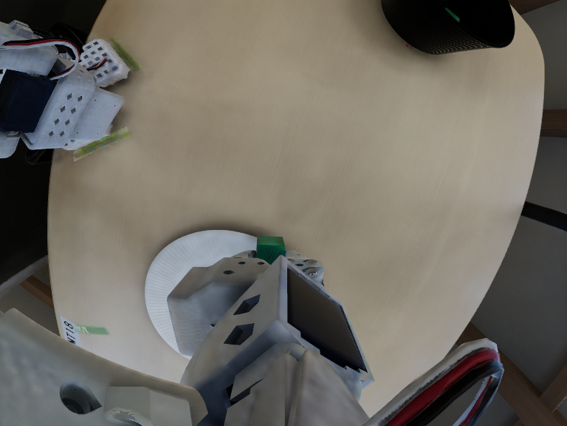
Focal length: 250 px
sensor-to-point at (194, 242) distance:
8 in
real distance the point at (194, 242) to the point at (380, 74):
9 in
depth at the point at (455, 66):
8 in
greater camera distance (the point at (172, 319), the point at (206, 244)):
the point at (206, 244)
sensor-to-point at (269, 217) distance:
9 in
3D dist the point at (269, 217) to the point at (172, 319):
6 in
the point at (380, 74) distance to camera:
8 in
